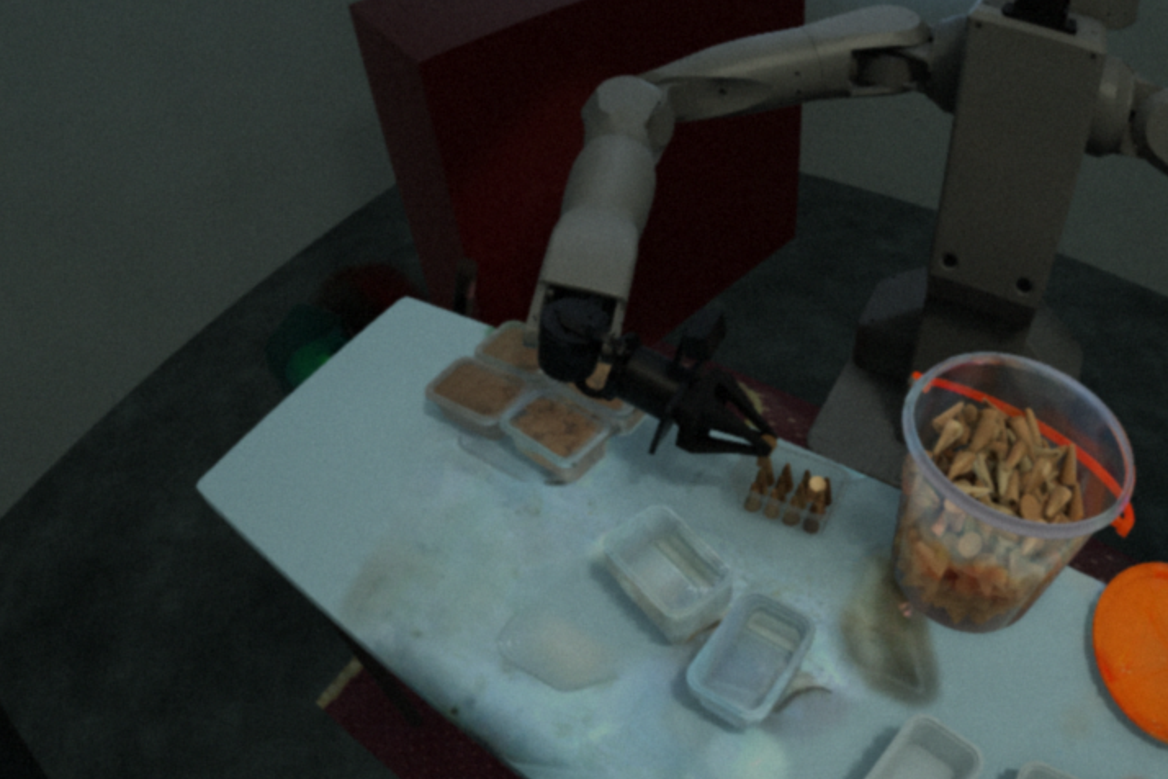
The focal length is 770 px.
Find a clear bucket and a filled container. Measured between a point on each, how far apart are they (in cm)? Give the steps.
Clear bucket: at (977, 575), depth ≈ 58.7 cm
Filled container: at (468, 390), depth ≈ 87.8 cm
Gap across the image ≈ 50.3 cm
Depth gap = 87.8 - 58.7 = 29.1 cm
Distance = √(gap across the image² + depth gap²) = √(50.3² + 29.1²) = 58.1 cm
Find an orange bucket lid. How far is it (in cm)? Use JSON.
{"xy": [1159, 616], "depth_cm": 63.2}
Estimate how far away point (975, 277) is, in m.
1.031
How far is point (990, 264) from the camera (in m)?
1.001
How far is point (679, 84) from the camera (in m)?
0.951
